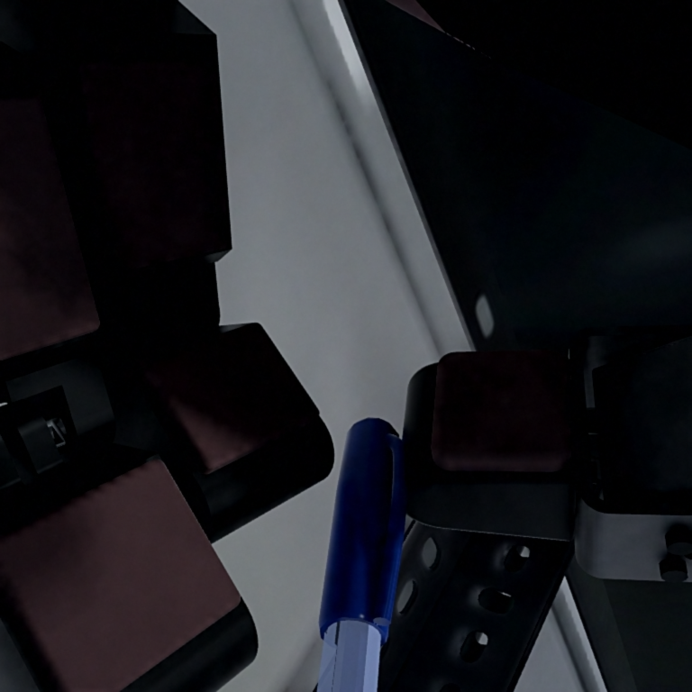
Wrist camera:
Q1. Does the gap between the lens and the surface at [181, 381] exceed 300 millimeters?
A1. no

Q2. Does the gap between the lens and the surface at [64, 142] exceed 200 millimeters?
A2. no

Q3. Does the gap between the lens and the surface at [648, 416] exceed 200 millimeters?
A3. no

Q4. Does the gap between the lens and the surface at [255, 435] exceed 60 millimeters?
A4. yes

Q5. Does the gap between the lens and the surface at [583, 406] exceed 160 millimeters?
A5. no

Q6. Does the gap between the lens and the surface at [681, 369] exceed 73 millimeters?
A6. yes

